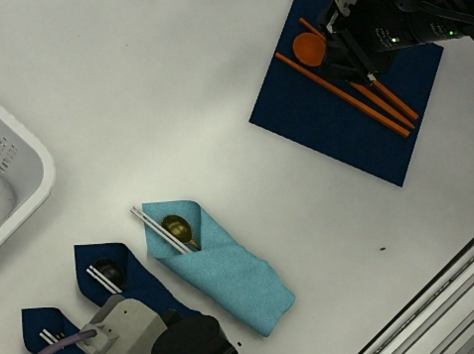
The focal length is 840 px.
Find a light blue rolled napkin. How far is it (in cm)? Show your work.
Position in the image: (255, 289)
Edge pixels: (142, 205), (284, 313)
Size in pixels = √((284 − 142)² + (313 − 205)²) = 178 px
Physical size ≈ 19.7 cm
Depth = focal length × physical size ÷ size in pixels = 840 × 19.7 ÷ 178 = 93.0 cm
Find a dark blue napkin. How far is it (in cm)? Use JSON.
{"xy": [335, 130], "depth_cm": 99.9}
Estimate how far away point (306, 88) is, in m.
1.01
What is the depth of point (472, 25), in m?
0.76
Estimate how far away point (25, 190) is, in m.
0.88
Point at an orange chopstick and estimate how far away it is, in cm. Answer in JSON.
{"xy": [396, 103], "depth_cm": 101.6}
